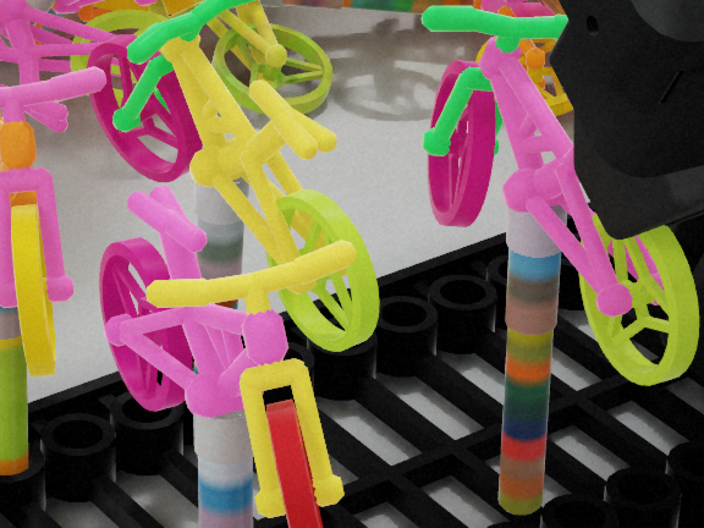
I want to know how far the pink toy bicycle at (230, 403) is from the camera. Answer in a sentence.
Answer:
The distance between the lens and the pink toy bicycle at (230, 403) is 0.412 m.
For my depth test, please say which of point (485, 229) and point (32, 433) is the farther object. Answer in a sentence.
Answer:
Depth comparison of point (485, 229) and point (32, 433): the farther is point (485, 229).
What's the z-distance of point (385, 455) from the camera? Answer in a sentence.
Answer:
Point (385, 455) is at a depth of 0.512 m.
